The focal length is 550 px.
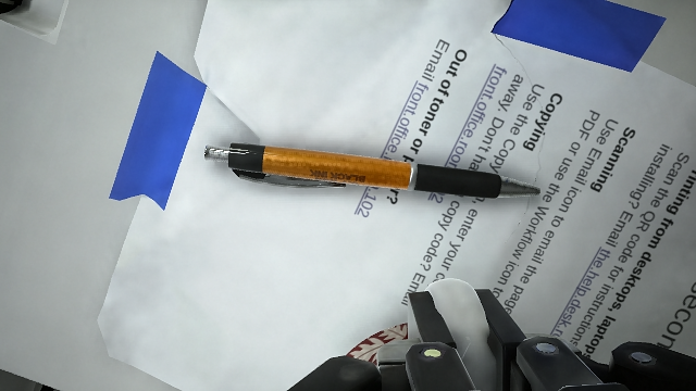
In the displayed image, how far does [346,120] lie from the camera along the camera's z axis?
22.9 centimetres

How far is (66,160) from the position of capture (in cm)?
23.6

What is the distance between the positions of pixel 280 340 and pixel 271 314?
1.3 cm

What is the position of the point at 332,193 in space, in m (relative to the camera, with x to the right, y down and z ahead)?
(-0.007, -0.001, 0.239)

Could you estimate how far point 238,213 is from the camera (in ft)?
0.789

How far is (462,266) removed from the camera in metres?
0.247

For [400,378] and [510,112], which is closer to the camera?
[400,378]

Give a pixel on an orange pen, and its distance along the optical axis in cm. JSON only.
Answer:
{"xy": [375, 166], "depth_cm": 22.5}

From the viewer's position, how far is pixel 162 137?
9.19 inches

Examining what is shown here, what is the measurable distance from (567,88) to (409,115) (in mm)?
66

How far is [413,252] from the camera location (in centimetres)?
24.5

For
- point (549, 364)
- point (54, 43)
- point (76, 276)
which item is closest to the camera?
point (549, 364)

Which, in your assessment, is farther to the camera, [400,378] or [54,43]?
[54,43]

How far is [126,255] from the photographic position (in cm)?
24.1

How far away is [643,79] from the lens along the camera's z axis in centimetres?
22.9

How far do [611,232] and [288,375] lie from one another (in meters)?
0.160

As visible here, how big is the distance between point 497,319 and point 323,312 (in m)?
0.121

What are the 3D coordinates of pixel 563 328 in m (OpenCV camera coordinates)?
(0.099, 0.061, 0.254)
